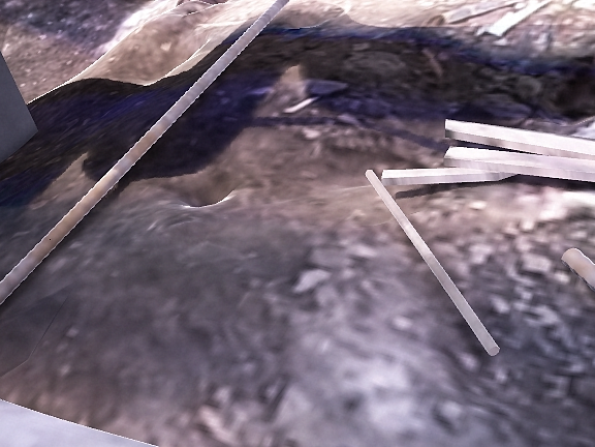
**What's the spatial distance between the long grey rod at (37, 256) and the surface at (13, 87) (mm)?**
243 mm.

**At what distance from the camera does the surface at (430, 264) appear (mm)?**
306 mm.

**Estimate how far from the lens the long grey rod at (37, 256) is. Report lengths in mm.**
377 mm.

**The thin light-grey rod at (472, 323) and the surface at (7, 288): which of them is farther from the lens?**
The surface at (7, 288).

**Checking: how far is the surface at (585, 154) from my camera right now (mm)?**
346 mm.

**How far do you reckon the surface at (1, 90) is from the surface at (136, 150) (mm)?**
190 mm.

